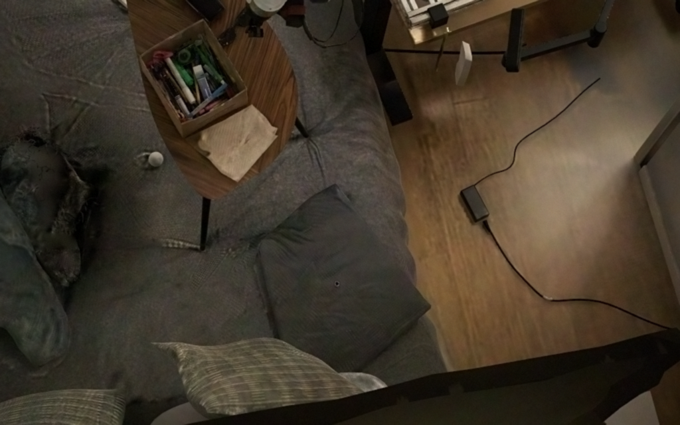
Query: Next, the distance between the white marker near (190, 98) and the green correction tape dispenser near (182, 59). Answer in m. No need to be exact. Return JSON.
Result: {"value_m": 0.1}
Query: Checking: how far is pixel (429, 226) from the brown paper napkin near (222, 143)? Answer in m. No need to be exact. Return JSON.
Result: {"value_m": 1.1}
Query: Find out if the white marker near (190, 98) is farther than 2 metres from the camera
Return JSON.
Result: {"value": true}
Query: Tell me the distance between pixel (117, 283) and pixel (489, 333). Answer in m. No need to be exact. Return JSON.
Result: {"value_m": 1.2}
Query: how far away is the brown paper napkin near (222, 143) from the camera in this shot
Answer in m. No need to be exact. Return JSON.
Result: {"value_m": 4.4}
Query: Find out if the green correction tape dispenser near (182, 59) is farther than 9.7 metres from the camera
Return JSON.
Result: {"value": false}
